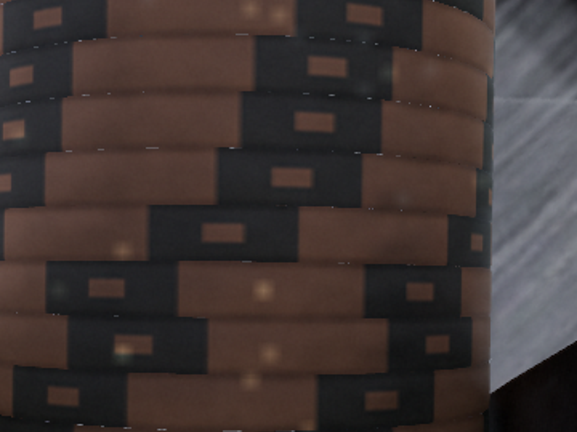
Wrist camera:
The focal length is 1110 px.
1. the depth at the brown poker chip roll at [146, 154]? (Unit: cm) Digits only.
6.6
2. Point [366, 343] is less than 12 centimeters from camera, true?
yes
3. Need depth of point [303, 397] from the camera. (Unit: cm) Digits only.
6.5
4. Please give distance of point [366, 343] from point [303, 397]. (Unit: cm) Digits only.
0.5
